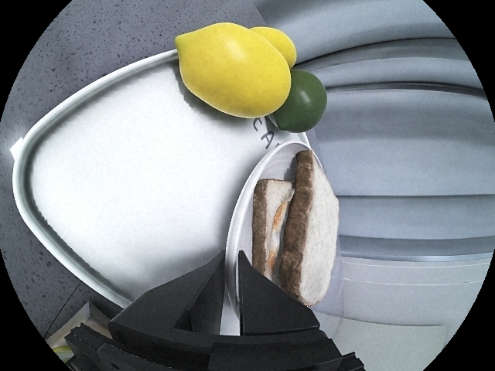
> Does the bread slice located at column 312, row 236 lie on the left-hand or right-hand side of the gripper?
right
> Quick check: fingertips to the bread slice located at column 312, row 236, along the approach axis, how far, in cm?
1.8 cm
